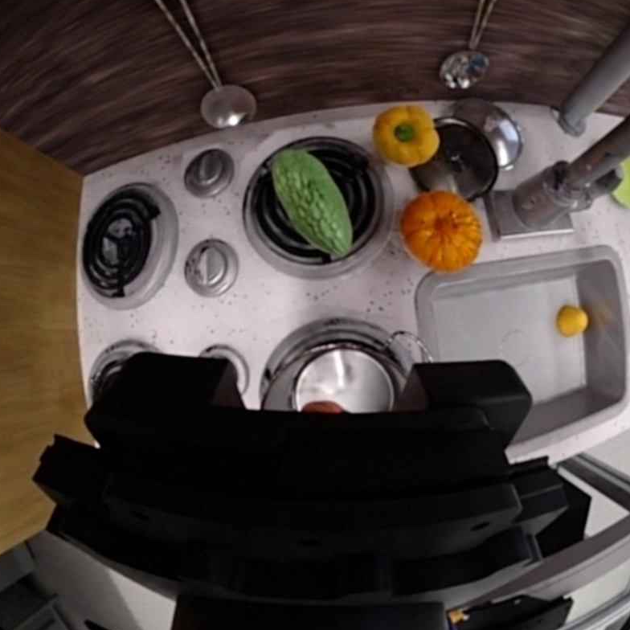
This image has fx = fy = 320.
Prompt: Pick the farther one: the kitchen utensil seen at (x=456, y=75) or the point at (x=88, y=154).
Response: The point at (x=88, y=154).

Prompt: what depth is the tap spout seen at (x=609, y=147) at
Response: 11.3 centimetres.

Prompt: Next, the distance between the green bitter melon seen at (x=322, y=212) and the lid seen at (x=504, y=129).
Response: 20.9 centimetres.

Prompt: how far between the orange pumpkin seen at (x=456, y=238) and the yellow bell pepper seen at (x=409, y=145)
Response: 7.3 centimetres.

Prompt: I'm trying to figure out if the yellow bell pepper seen at (x=409, y=145) or the point at (x=71, y=452) is closer to the camera. Which?
Response: The point at (x=71, y=452).

Prompt: camera to the orange pumpkin seen at (x=456, y=238) distance pls
Response: 20.5 centimetres.

Prompt: Is the lid seen at (x=504, y=129) more distant from the camera than 40 centimetres? True or false?
Response: False.

